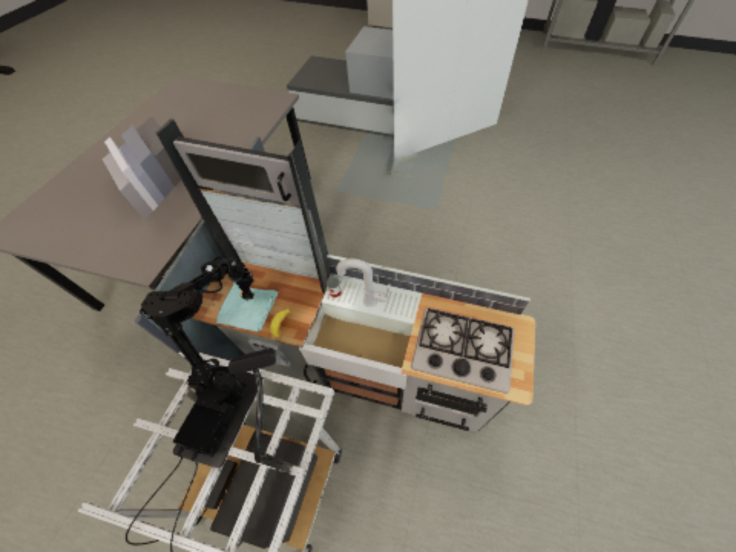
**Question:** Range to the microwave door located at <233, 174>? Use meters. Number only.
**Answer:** 0.92

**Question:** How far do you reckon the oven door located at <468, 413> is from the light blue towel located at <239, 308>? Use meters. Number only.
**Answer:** 0.87

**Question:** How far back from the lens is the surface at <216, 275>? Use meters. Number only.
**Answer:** 0.92

